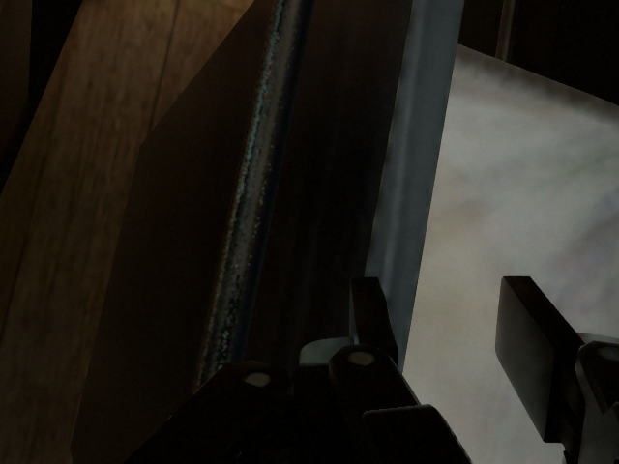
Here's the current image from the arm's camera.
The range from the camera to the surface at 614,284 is forty-eight centimetres.
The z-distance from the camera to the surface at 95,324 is one hundred one centimetres.
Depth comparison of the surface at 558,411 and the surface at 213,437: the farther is the surface at 558,411.
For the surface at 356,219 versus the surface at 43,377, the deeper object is the surface at 43,377.
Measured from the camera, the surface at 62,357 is ninety-nine centimetres away.
